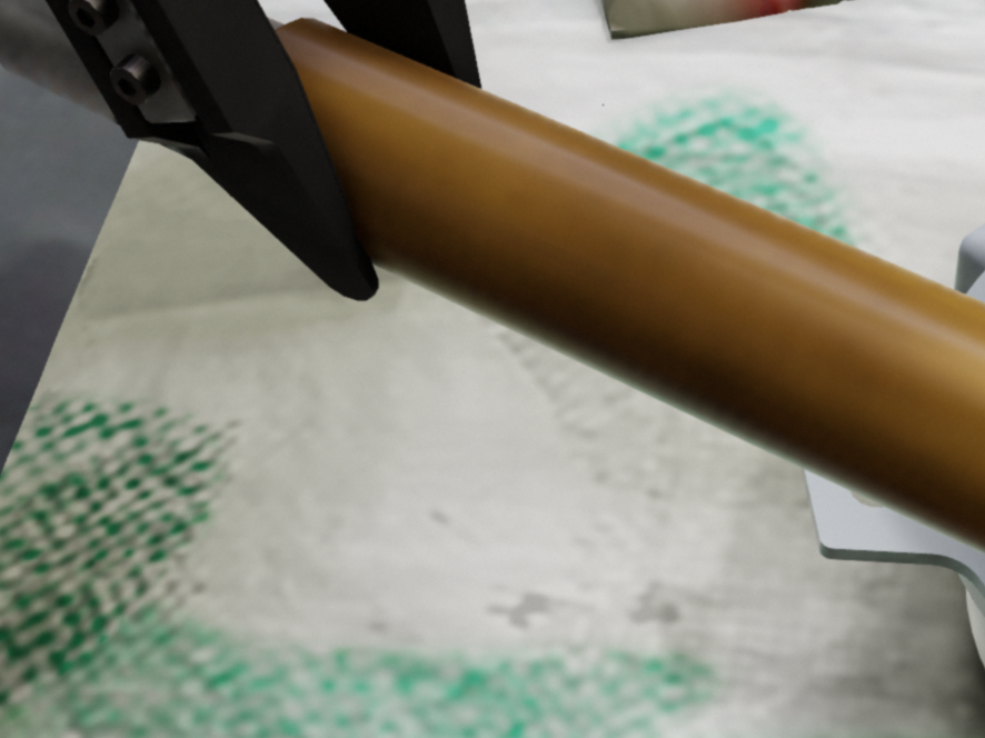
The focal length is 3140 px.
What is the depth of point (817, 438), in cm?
36.4
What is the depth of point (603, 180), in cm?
37.7
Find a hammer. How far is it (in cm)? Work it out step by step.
Location: (874, 343)
Edges: (617, 380), (708, 185)
Apparent size = sqrt((708 - 617)^2 + (380 - 185)^2) = 215 px
Physical size ≈ 2.6 cm
Distance from the camera = focal length * physical size / apparent size = 3140 * 2.6 / 215 = 38.0 cm
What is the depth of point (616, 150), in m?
0.384
